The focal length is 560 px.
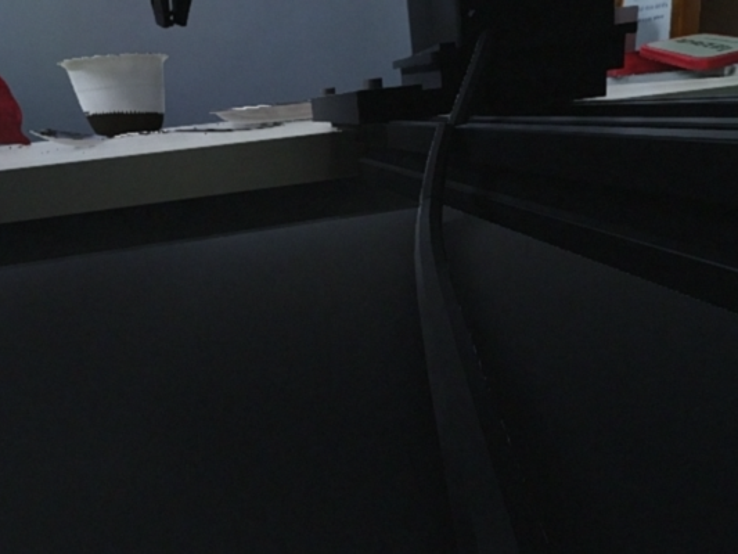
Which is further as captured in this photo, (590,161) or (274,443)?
(590,161)

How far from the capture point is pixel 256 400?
0.07 m

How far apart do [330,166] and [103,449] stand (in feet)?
0.81

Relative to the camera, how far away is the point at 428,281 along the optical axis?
0.09m

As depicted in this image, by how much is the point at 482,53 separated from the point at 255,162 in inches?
5.33

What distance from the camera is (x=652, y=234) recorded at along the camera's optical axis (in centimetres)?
11.0

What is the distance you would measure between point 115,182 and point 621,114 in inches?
8.92

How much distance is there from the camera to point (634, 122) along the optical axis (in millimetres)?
131

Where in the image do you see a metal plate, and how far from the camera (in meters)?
(277, 112), 0.519 meters

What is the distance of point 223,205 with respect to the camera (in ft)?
1.12

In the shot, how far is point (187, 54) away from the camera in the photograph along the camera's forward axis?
1155 mm

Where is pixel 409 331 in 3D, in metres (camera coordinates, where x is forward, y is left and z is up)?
(0.087, -0.006, -0.009)

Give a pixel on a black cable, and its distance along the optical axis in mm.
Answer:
(497, 511), 38 mm

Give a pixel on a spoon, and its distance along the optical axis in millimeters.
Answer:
[69, 140], 412 millimeters

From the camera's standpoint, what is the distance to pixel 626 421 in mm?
60

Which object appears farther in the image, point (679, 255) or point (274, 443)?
point (679, 255)

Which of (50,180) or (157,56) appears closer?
(50,180)

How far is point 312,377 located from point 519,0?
176 mm

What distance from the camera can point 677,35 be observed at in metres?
0.74

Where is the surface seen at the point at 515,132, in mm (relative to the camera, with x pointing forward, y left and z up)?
(143, -37, 37)

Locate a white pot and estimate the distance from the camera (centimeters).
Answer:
(104, 86), 61.3 centimeters
